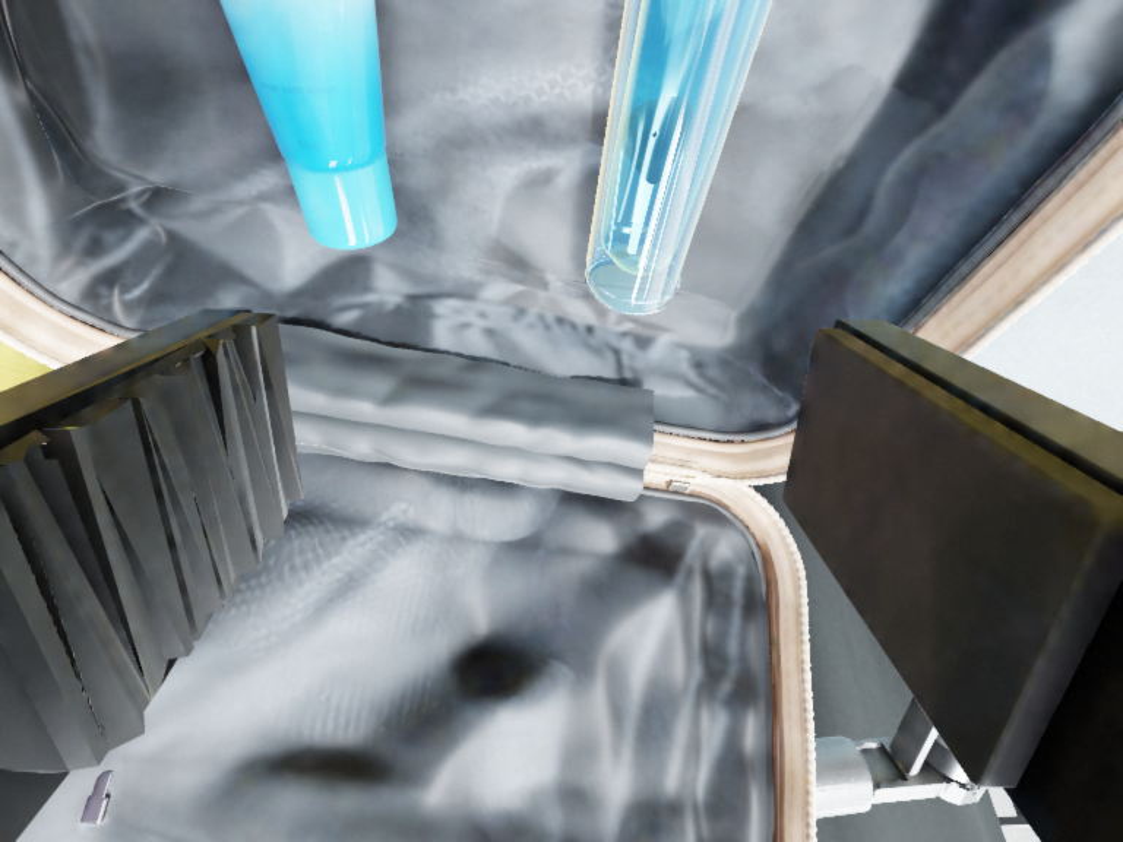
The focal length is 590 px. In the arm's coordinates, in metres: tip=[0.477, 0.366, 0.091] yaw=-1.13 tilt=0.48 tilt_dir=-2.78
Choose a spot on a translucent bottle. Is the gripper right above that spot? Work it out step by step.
Translucent bottle: pixel (696, 94)
Spot straight below the gripper: (573, 38)
Error right in the picture ≈ 0.033 m
Error up in the picture ≈ 0.000 m
Picture right, in the arm's axes = (cos(yaw), sin(yaw)) = (cos(-1.13), sin(-1.13)) = (0.427, -0.904)
Picture up, in the arm's axes = (-sin(yaw), cos(yaw)) = (0.904, 0.427)
Move = error right × picture right + error up × picture up = 0.033 × (0.427, -0.904) + 0.000 × (0.904, 0.427) = (0.014, -0.030) m
Goal = tip + move = (0.477, 0.366) + (0.014, -0.030) = (0.491, 0.336) m
Length of the move = √(0.014² + (-0.030)²) = 0.033 m
Lined up (within 0.02 m)? 0.033 ≥ 0.02, so no
